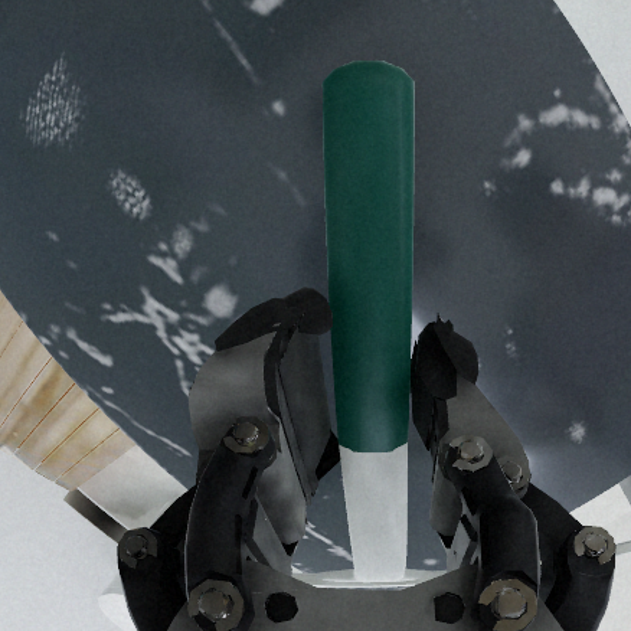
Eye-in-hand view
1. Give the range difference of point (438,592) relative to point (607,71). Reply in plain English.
Close to -185 mm.
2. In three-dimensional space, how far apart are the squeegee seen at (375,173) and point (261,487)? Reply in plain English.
About 71 mm.
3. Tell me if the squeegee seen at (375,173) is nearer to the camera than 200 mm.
Yes.
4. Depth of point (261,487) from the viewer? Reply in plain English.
Its depth is about 84 mm.
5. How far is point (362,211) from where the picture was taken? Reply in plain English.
That's 96 mm.
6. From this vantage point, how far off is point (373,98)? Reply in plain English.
Looks like 87 mm.
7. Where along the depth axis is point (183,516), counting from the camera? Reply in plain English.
Estimated at 86 mm.
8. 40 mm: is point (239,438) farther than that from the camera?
Yes.
